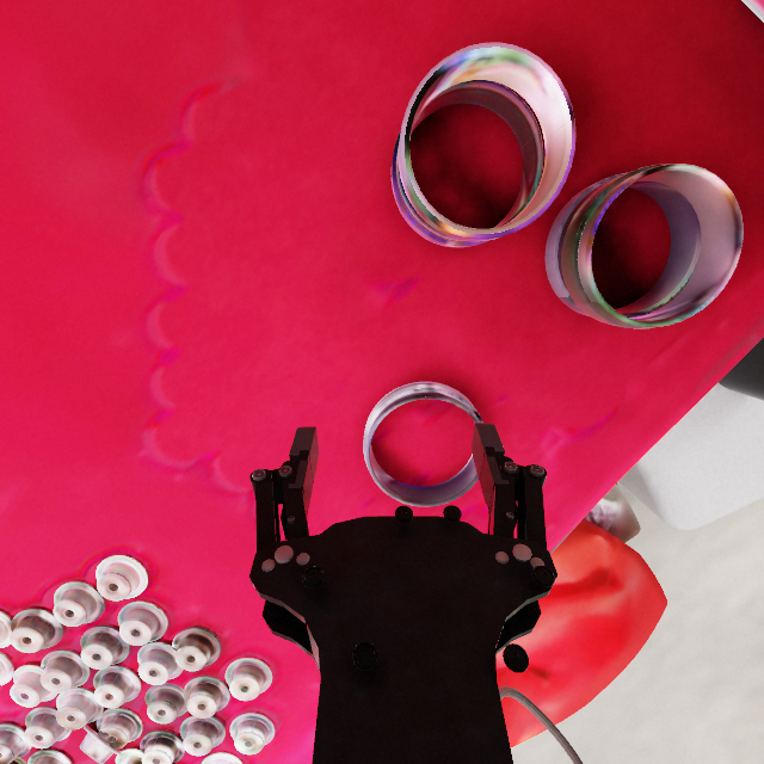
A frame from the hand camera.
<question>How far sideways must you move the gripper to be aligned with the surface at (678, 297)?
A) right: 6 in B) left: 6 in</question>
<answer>A</answer>
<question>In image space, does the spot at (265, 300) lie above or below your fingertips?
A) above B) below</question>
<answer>A</answer>
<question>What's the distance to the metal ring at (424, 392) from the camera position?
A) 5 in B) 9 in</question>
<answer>B</answer>
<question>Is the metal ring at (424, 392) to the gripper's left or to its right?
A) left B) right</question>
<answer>B</answer>
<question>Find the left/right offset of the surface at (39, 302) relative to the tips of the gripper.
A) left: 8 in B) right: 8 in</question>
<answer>A</answer>
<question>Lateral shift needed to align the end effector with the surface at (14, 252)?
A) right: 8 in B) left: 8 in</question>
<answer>B</answer>
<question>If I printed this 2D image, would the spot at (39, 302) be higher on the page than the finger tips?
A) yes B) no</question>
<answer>A</answer>
